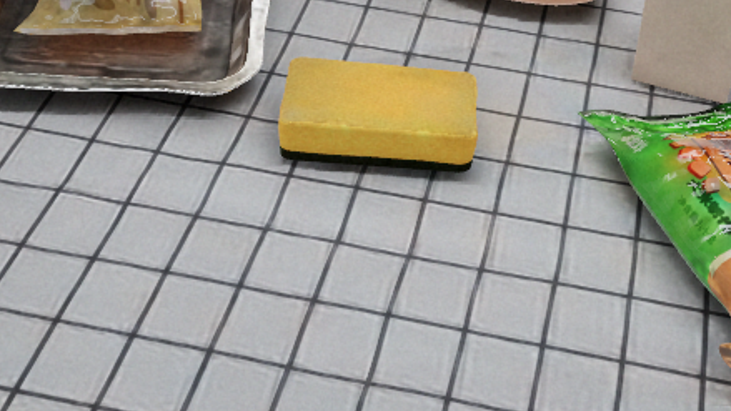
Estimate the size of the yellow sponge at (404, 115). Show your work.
True size ≈ 10.8 cm
Endpoints: (279, 107), (475, 121)
Size in the image = √((475 − 279)² + (121 − 107)²) = 196 px
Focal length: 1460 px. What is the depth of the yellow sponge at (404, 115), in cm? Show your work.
Depth = focal length × true size ÷ size in the image = 1460 × 10.8 ÷ 196 = 80.4 cm
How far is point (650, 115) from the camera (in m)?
0.877
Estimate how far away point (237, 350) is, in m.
0.694
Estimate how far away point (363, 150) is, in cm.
80.6
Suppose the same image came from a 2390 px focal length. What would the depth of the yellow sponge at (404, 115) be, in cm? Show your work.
Depth = focal length × true size ÷ size in the image = 2390 × 10.8 ÷ 196 = 131.7 cm
